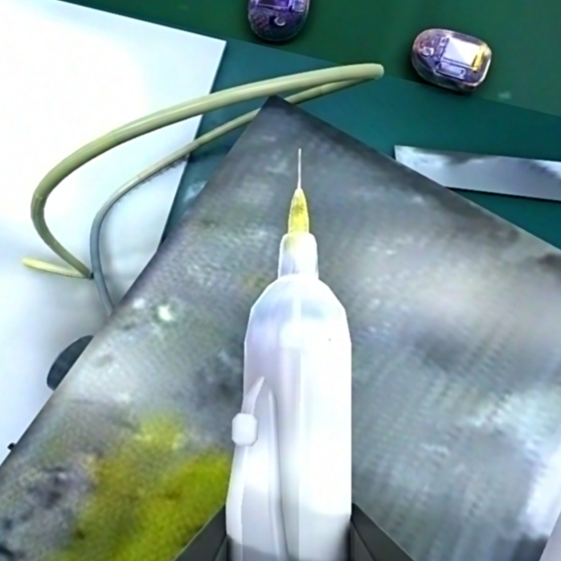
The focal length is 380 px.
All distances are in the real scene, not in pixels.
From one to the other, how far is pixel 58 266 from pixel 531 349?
8.02 inches

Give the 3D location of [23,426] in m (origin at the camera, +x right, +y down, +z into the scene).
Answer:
(-0.118, 0.067, 0.169)

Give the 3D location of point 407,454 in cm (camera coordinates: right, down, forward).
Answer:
(3.9, 5.4, 11.4)

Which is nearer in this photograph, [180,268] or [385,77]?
[180,268]

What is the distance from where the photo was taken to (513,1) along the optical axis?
248 millimetres

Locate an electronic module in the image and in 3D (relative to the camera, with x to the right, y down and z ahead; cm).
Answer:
(467, 67), at (10.2, -11.5, 22.1)

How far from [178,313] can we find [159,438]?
0.130 ft

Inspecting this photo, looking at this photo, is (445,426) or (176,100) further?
(176,100)

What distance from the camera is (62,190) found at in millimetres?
203

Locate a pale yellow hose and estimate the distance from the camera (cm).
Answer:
[358, 75], 12.9 cm

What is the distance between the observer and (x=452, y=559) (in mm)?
105

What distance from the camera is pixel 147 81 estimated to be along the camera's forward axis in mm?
223

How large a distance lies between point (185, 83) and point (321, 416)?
0.21 m

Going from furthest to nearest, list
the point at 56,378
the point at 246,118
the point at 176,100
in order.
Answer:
1. the point at 176,100
2. the point at 246,118
3. the point at 56,378

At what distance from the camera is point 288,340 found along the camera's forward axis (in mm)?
78

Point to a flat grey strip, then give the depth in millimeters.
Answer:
(547, 187), 207 millimeters

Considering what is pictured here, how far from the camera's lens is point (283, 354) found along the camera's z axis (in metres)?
0.08

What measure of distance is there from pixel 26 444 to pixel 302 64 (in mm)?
227

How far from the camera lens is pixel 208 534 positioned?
67 millimetres

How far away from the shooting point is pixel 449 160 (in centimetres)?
21.1
